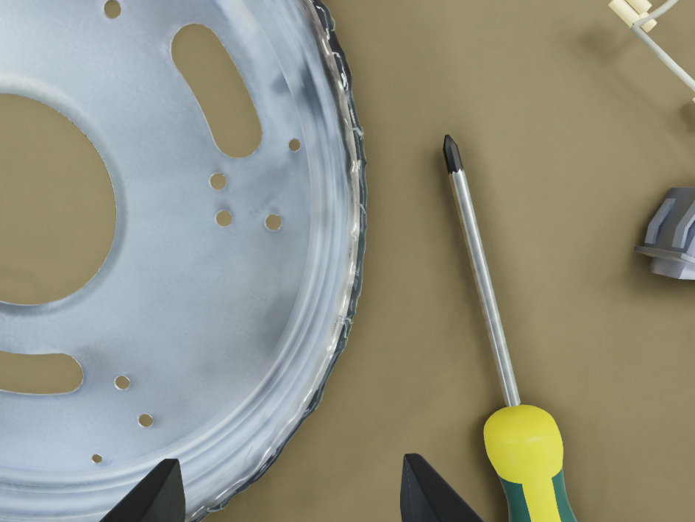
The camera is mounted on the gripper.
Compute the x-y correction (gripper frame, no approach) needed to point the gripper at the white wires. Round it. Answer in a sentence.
To aim the arm at the white wires, jog it 10 cm right and 8 cm up.
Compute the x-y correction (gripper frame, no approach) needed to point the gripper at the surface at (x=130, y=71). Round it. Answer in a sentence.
To aim the arm at the surface at (x=130, y=71), jog it 5 cm left and 7 cm up.
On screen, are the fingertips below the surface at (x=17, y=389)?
Yes.
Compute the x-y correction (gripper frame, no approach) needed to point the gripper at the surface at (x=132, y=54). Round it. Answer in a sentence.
To aim the arm at the surface at (x=132, y=54), jog it 5 cm left and 7 cm up.
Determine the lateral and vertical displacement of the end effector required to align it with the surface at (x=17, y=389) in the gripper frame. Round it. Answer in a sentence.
The in-plane displacement from the gripper axis to the surface at (x=17, y=389) amounts to 11 cm left and 4 cm down.
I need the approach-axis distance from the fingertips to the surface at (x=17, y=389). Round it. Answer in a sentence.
To be level with the surface at (x=17, y=389), the gripper must still advance 9 cm.
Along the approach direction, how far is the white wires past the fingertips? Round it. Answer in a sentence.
In the gripper's forward direction, the gap from the tips to the white wires measures 8 cm.
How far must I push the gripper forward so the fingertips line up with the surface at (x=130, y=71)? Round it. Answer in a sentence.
Counting only the direction the gripper points, the surface at (x=130, y=71) is ahead of the jaw tips by 11 cm.
